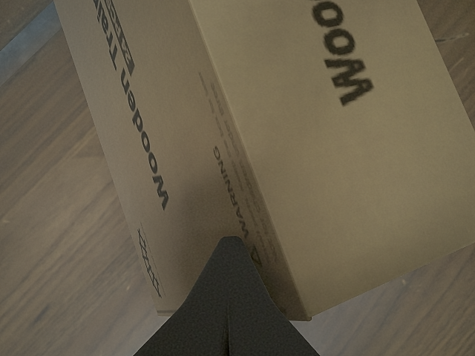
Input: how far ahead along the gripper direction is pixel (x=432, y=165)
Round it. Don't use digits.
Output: one centimetre
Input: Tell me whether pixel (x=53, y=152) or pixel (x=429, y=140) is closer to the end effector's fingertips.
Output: pixel (x=429, y=140)
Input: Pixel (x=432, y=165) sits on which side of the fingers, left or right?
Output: right
